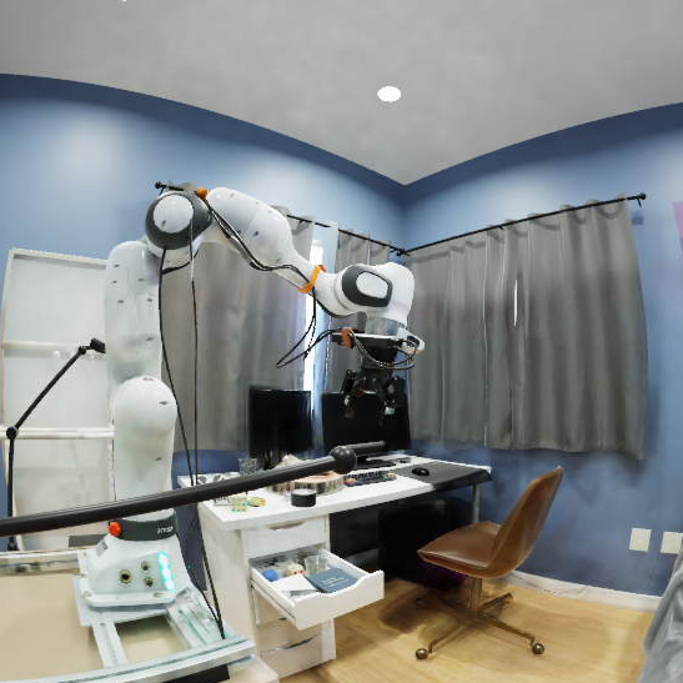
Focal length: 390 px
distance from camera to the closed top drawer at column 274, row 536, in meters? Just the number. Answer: 1.23
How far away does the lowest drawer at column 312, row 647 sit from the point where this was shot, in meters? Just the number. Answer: 1.23
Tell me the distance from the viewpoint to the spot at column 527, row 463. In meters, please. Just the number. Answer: 1.90
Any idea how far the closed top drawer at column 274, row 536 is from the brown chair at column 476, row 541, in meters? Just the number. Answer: 0.94
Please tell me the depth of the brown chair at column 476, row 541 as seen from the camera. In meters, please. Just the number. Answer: 1.54
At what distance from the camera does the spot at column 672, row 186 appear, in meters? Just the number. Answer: 1.38
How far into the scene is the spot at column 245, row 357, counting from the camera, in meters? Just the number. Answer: 1.94
